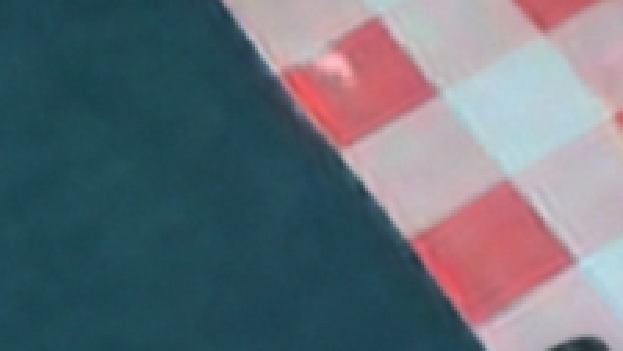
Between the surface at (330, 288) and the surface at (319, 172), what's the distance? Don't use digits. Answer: five centimetres
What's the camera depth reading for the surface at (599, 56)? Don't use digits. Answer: one hundred twelve centimetres
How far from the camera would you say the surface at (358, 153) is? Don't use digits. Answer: one hundred eleven centimetres
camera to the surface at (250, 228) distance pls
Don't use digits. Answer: one hundred ten centimetres
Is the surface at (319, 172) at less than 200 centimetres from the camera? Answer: yes
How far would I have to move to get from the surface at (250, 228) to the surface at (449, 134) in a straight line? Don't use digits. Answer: seven centimetres
